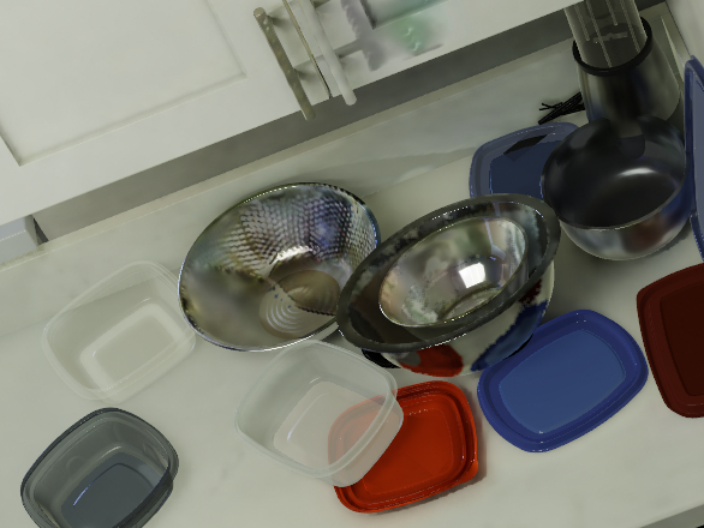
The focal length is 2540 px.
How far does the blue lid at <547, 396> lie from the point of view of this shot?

2.94 metres

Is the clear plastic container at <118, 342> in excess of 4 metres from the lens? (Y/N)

N

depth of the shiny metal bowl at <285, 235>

3.20 metres

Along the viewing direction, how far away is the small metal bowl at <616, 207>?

3.09 metres

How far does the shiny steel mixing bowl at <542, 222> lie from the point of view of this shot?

2.95 metres

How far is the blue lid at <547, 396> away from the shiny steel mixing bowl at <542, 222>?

0.20 metres

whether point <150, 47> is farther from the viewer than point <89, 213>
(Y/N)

N

